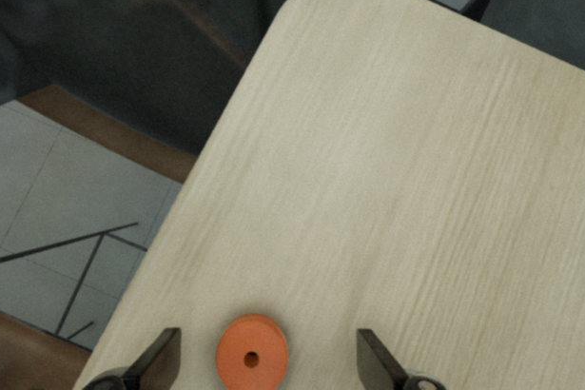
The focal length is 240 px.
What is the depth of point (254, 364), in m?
0.124
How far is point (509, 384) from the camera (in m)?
0.133
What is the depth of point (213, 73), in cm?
32.7
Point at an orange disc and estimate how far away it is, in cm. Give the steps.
Pixel: (232, 360)
Opposite edges: (216, 351), (287, 351)
Apparent span = 287 - 216 = 71 px
Real span ~ 3.6 cm
Distance = focal length * real span / apparent span = 240 * 3.6 / 71 = 12.2 cm
